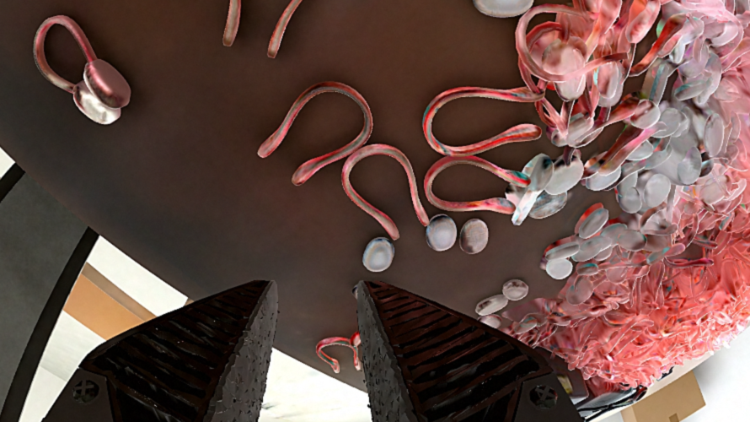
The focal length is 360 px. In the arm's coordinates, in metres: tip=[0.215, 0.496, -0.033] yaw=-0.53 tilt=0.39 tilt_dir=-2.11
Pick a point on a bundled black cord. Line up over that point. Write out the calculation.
Bundled black cord: at (627, 399)
Where the gripper would land: (319, 206)
Error right in the image ≈ 0.278 m
Error up in the image ≈ -0.192 m
Image right, in the arm's axes = (cos(yaw), sin(yaw)) = (cos(-0.53), sin(-0.53)) = (0.863, -0.506)
Image up, in the arm's axes = (-sin(yaw), cos(yaw)) = (0.506, 0.863)
Move = error right · image right + error up · image up = 0.278 · (0.863, -0.506) + (-0.192) · (0.506, 0.863) = (0.143, -0.306) m
Goal = tip + move = (0.215, 0.496) + (0.143, -0.306) = (0.358, 0.190) m
Length of the move = √(0.143² + (-0.306)²) = 0.338 m
Lined up to begin with (within 0.02 m)? 0.338 ≥ 0.02, so no
